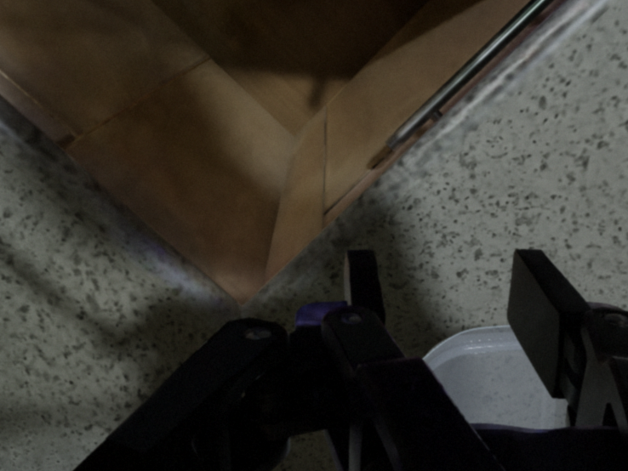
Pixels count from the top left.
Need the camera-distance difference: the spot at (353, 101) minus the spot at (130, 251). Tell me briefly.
Looks like 490mm.
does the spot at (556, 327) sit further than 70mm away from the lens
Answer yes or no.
yes
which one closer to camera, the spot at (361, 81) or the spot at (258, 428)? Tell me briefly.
The spot at (258, 428), it seems.
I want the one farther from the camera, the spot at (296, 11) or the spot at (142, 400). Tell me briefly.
Looks like the spot at (296, 11).
